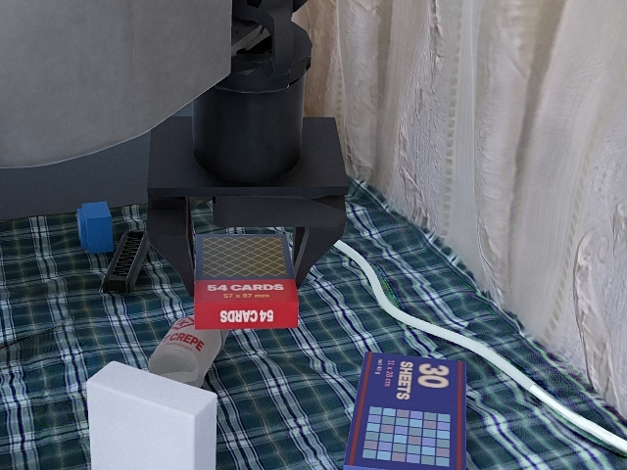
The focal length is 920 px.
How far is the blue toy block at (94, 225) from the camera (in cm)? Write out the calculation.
Actual size ≈ 4.2 cm
Edge pixels: (93, 202), (97, 253)
Apparent size = √((97 - 93)² + (253 - 202)²) = 51 px
Depth = focal length × actual size / apparent size = 920 × 4.2 / 51 = 75.8 cm
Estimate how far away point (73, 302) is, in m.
0.672
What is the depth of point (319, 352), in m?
0.631
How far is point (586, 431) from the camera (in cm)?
57.2
